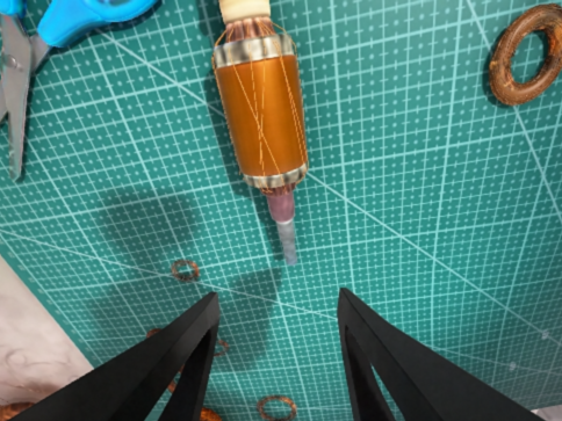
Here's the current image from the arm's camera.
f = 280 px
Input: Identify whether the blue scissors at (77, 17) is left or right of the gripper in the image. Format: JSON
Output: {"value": "left"}
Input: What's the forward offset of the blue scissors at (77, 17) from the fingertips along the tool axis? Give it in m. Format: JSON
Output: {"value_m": 0.044}
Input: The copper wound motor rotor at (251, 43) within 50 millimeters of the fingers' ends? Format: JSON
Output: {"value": false}
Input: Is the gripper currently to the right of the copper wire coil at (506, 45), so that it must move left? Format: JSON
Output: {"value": false}
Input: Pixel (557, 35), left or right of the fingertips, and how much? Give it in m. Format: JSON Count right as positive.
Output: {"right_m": 0.116}
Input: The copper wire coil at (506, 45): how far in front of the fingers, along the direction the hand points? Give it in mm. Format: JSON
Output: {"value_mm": 46}
